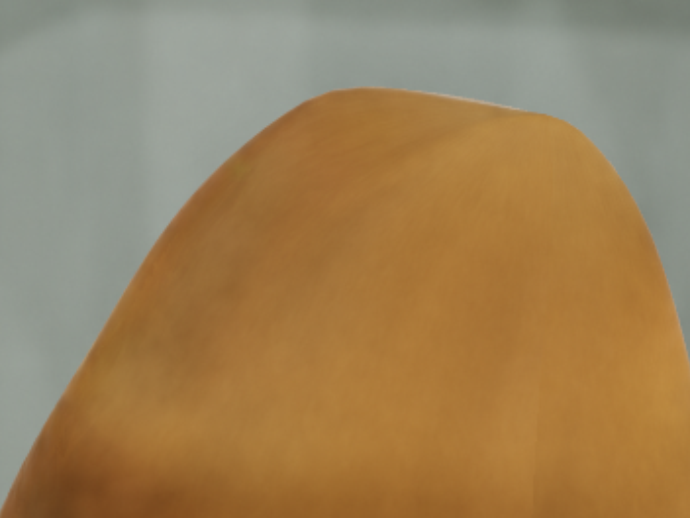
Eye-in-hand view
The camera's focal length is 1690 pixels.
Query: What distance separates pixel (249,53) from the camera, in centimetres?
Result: From where the picture was taken, pixel (249,53) is about 20 centimetres away.
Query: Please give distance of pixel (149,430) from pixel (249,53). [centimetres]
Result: Taking depth into account, pixel (149,430) and pixel (249,53) are 10 centimetres apart.
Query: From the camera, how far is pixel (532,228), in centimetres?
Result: From the lens, pixel (532,228) is about 11 centimetres away.
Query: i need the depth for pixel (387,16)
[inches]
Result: Seen from the camera, pixel (387,16) lies at a depth of 8 inches.
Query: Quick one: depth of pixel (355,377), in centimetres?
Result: Along the camera's viewing axis, pixel (355,377) is 11 centimetres out.
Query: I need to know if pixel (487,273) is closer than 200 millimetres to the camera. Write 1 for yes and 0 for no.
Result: 1
